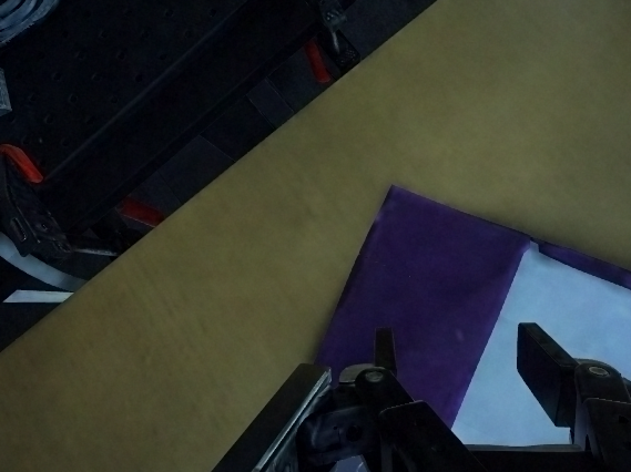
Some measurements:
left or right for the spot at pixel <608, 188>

From the hand's current position, the spot at pixel <608, 188> is to the right.

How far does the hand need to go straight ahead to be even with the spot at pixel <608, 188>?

Along where the gripper points, the separation between its tips and the spot at pixel <608, 188> is 11.8 cm.

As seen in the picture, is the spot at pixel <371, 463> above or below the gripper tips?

The spot at pixel <371, 463> appears below the gripper tips in the picture.

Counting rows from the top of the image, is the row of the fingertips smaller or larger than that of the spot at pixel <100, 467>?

The row number is smaller for the fingertips.

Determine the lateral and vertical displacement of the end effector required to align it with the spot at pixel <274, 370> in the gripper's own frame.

The sideways and vertical offset from the gripper's axis to the spot at pixel <274, 370> is 10.4 cm to the left and 6.8 cm down.

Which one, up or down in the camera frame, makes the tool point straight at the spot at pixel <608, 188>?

In the wrist camera frame, the gripper points at the spot at pixel <608, 188> by going up.

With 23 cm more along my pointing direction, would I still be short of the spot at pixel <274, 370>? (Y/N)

N

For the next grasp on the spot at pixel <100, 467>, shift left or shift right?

For alignment with the spot at pixel <100, 467>, the direction of travel is left.

